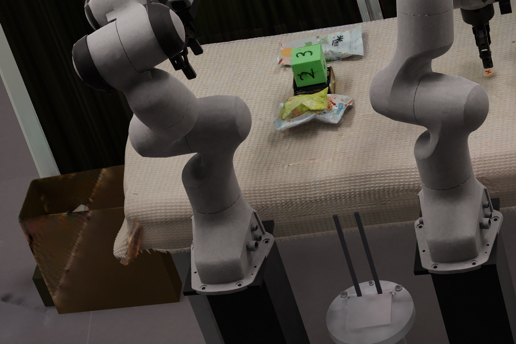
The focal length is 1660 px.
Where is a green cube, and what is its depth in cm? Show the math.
Position in the image: (310, 60)
Edge pixels: (305, 46), (312, 84)
Span in pixels = √((312 - 305)² + (84 - 46)²) = 39 px
Real span ≈ 9.3 cm
Depth = focal length · real span / span in pixels = 1660 · 9.3 / 39 = 395.8 cm
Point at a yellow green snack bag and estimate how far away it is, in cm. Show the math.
Position in the image: (313, 101)
Edge pixels: (280, 111), (327, 99)
Span in pixels = √((327 - 280)² + (111 - 99)²) = 49 px
Real span ≈ 11.3 cm
Depth = focal length · real span / span in pixels = 1660 · 11.3 / 49 = 382.8 cm
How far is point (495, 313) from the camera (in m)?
3.542
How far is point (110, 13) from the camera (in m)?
3.142
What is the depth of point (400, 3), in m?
3.194
